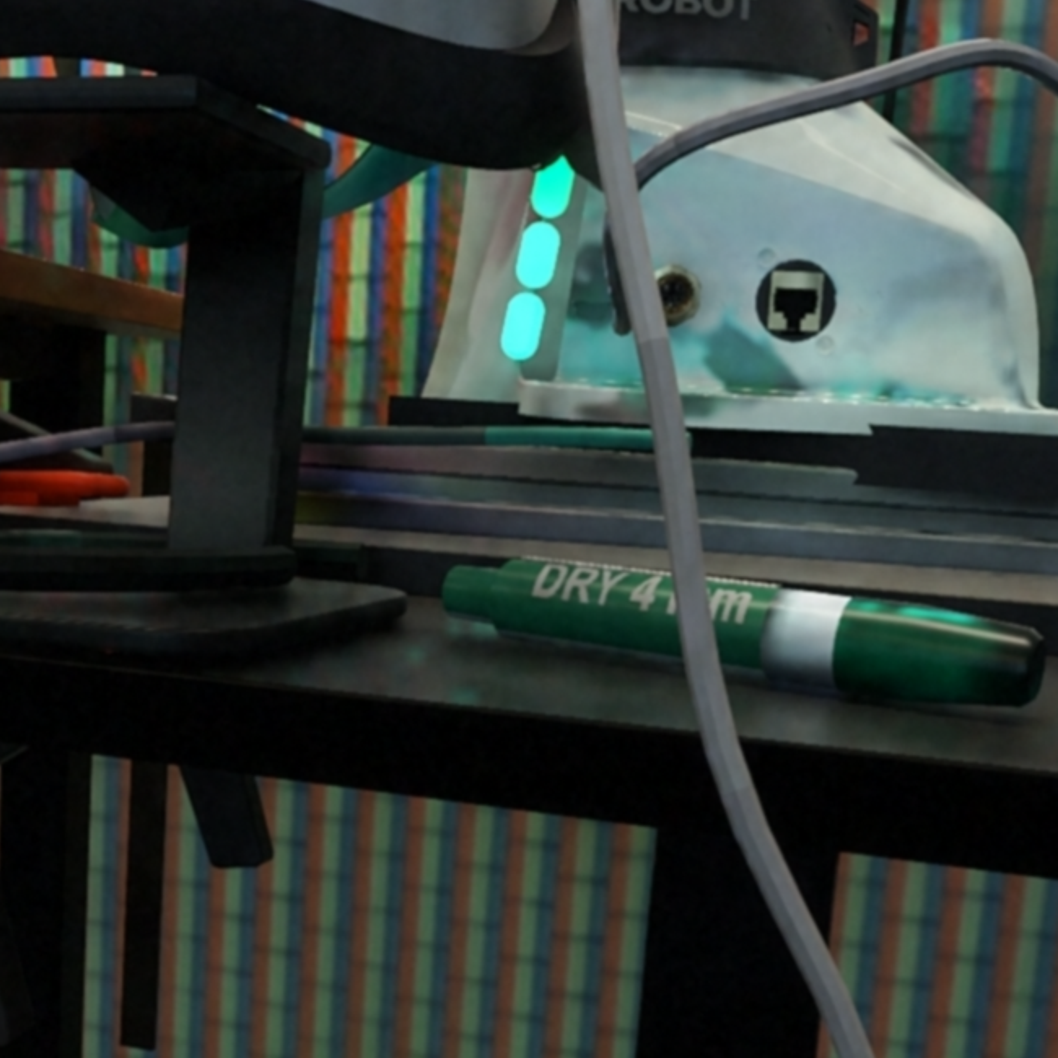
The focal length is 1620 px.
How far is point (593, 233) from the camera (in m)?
0.492
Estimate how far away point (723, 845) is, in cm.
53.3
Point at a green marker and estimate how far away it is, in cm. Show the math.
Location: (590, 606)
Opposite edges: (560, 647), (574, 561)
Apparent size = sqrt((574 - 560)^2 + (647 - 561)^2) = 87 px
Actual size: about 1.8 cm
Depth = focal length * actual size / apparent size = 1620 * 1.8 / 87 = 33.5 cm
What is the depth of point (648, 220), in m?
0.490
